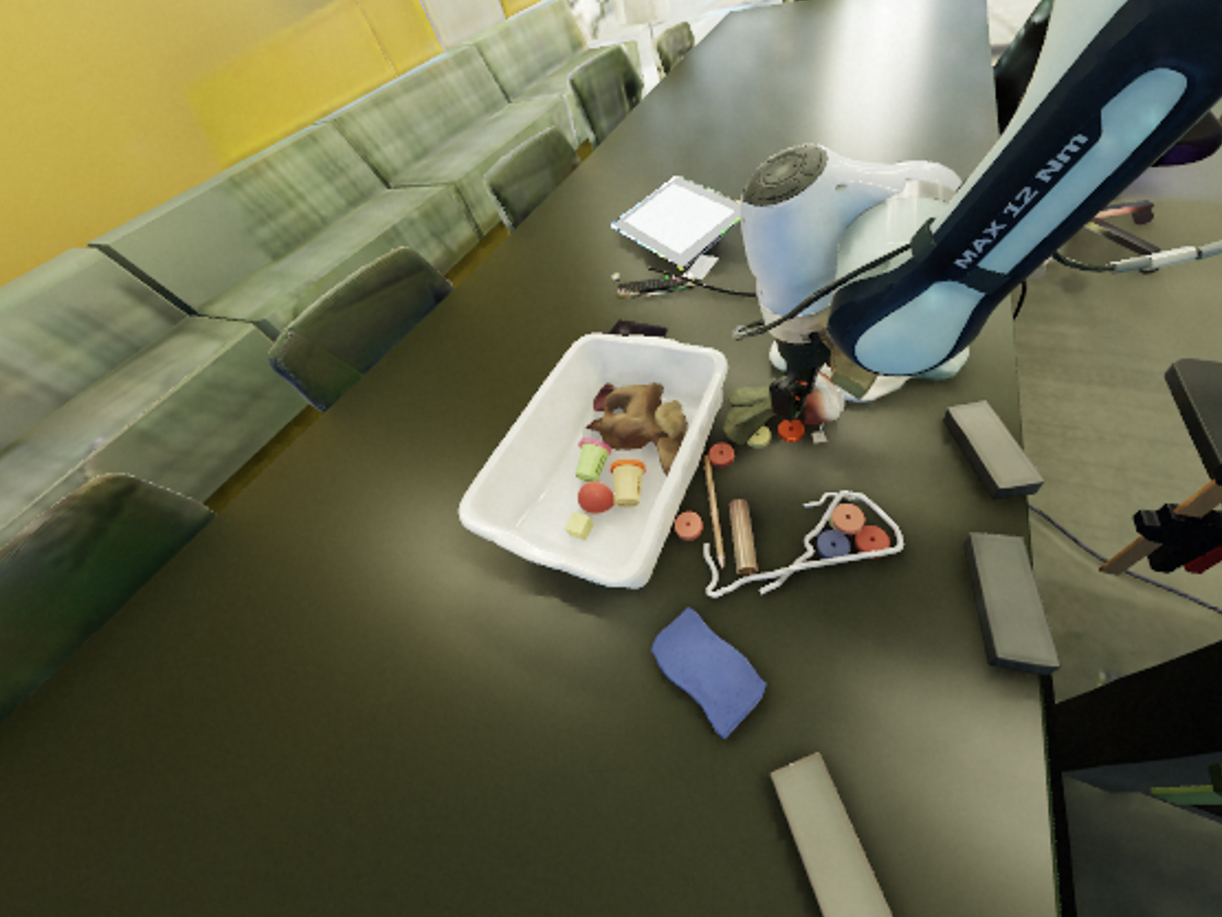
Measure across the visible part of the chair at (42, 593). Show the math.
Actual size: about 18.5 cm
Edges: (0, 550), (86, 639)
Size in the image = sqrt((86 - 0)^2 + (639 - 550)^2) = 124 px
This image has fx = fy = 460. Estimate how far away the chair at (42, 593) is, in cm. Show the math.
Distance from the camera = focal length * actual size / size in the image = 460 * 18.5 / 124 = 68.6 cm
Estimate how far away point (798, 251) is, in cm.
37.9
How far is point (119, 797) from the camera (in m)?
0.543
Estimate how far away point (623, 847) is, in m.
0.420
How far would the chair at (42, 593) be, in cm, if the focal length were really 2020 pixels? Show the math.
Distance from the camera = focal length * actual size / size in the image = 2020 * 18.5 / 124 = 301.4 cm
